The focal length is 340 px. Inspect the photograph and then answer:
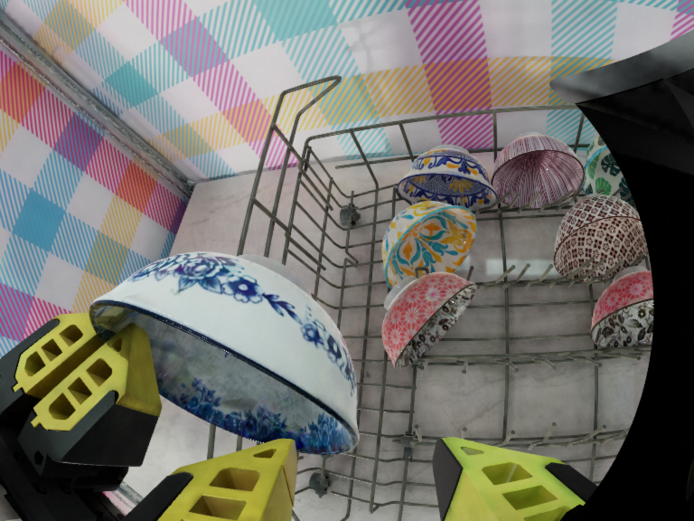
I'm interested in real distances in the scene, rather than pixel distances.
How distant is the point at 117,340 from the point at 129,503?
2.251 ft

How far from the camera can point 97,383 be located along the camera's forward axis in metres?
0.10

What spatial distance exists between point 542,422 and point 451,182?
329 millimetres

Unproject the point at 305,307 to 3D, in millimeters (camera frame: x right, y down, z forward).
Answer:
(-13, 15, 107)

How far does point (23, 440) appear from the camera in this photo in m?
0.08

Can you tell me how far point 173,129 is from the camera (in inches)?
23.15

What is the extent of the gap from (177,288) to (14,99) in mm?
675

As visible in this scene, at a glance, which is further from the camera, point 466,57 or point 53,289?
point 53,289

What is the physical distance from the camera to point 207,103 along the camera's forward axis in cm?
51.5

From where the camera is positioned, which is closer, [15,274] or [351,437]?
[351,437]

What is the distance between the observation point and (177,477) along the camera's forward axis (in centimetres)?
6.1

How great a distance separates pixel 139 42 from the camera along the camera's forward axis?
0.39 m

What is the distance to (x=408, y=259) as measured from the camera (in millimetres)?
408

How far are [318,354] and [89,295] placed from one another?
2.221ft

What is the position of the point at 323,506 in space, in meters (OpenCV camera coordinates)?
(-0.032, 0.330, 0.379)

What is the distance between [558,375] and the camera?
0.34 meters

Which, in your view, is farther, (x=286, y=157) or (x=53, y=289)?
(x=53, y=289)
